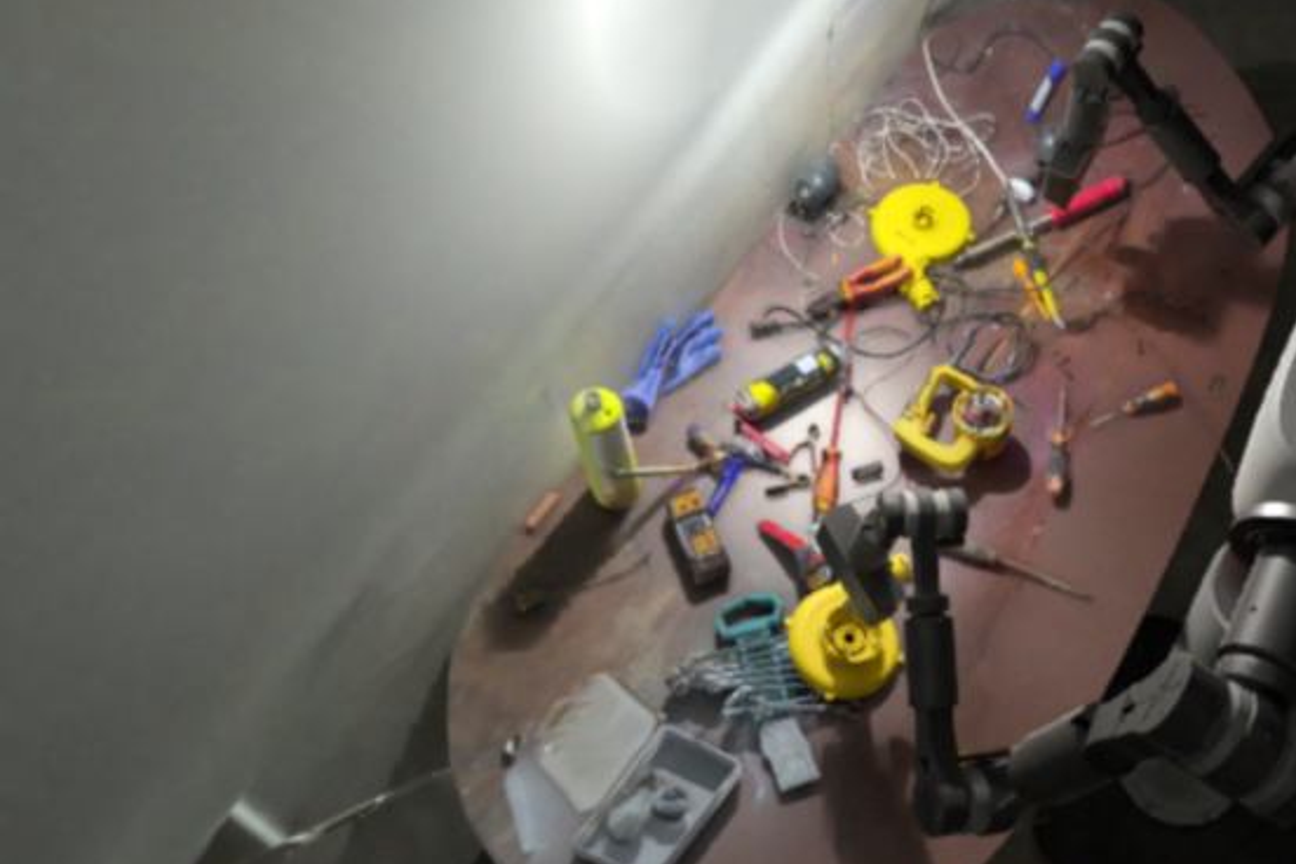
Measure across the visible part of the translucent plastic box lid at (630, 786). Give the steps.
True size ≈ 26.5 cm
Endpoints: (542, 722), (694, 833)
Size in the image = sqrt((694 - 542)^2 + (833 - 722)^2) = 188 px
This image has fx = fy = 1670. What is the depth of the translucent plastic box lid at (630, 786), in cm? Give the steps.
Depth = focal length * true size / size in the image = 1670 * 26.5 / 188 = 235.4 cm
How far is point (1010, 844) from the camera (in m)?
2.911
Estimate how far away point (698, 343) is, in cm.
254.7
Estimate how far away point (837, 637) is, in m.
2.288
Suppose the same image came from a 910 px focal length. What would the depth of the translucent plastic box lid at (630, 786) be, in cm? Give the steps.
Depth = focal length * true size / size in the image = 910 * 26.5 / 188 = 128.3 cm
